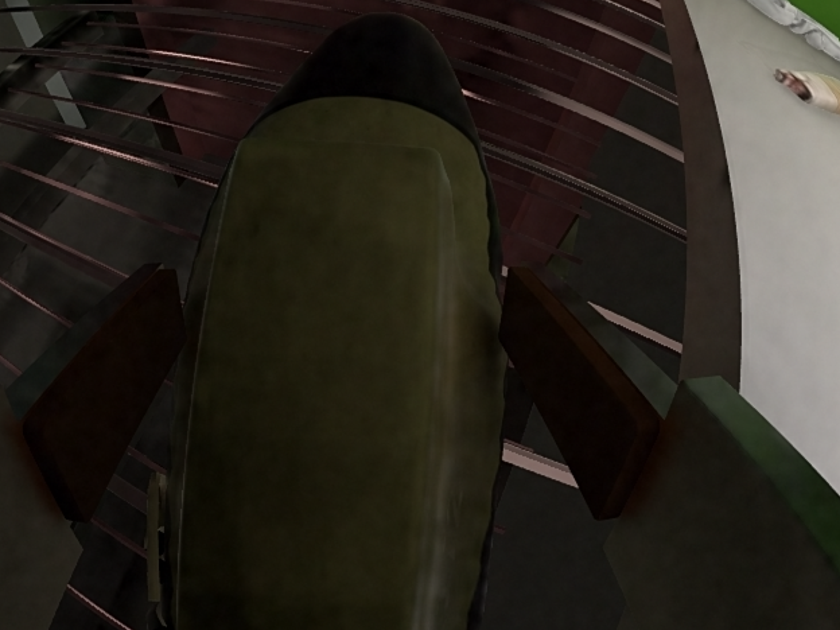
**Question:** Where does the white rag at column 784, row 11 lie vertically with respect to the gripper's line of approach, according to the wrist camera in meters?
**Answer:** Offset is 0.167 m up.

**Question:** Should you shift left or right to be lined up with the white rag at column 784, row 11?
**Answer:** It's right for the white rag at column 784, row 11.

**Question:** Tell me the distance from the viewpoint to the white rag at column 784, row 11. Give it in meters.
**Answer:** Close to 0.208 m.

